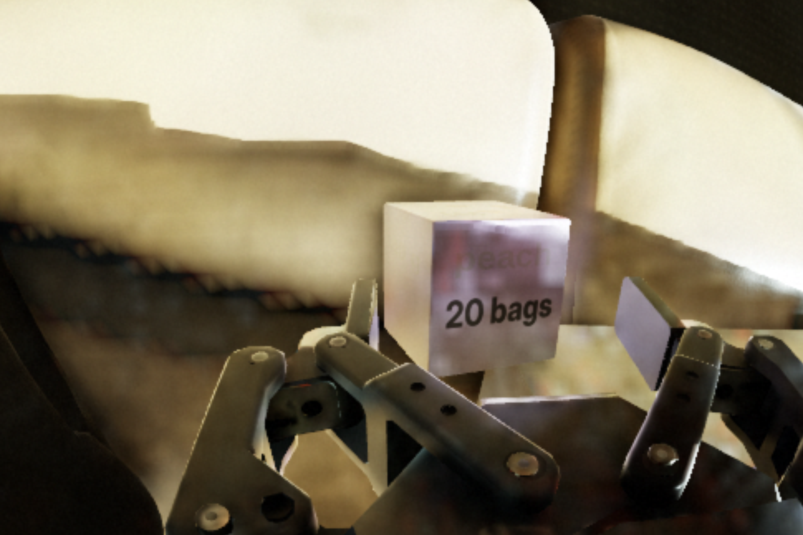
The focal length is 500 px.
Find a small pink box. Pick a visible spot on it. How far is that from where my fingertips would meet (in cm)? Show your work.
Where the fingertips would meet: at (496, 287), depth ≈ 17.1 cm
Small pink box: at (462, 305), depth ≈ 16.4 cm
Ahead = object depth - fingertip depth = 16.4 - 17.1 = -0.7 cm
Right of the fingertips ≈ -1.3 cm
Down from the fingertips ≈ 0.6 cm
Straight-line distance = √(ahead² + right² + down²) = √((-0.7)² + (-1.3)² + 0.6²) = 1.6 cm
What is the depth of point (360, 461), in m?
0.113
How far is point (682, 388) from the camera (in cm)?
8.8
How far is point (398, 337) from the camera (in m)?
0.197
